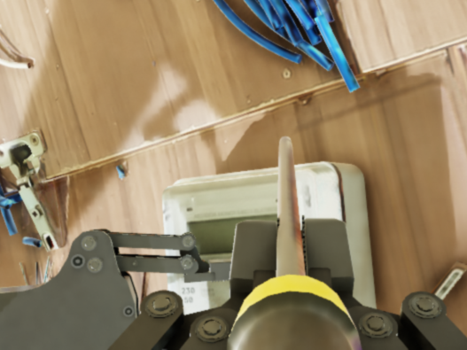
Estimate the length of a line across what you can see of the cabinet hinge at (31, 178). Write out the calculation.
Real span ≈ 8.0 cm
Edges: (15, 138), (59, 248)
Span in pixels = √((59 - 15)² + (248 - 138)²) = 118 px
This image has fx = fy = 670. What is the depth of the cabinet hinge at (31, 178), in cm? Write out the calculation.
Distance = focal length · real span / span in pixels = 670 · 8.0 / 118 = 45.4 cm
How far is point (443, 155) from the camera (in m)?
0.339
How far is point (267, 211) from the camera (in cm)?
32.7
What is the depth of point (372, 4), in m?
0.338
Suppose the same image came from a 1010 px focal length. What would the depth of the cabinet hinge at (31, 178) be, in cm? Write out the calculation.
Distance = focal length · real span / span in pixels = 1010 · 8.0 / 118 = 68.5 cm
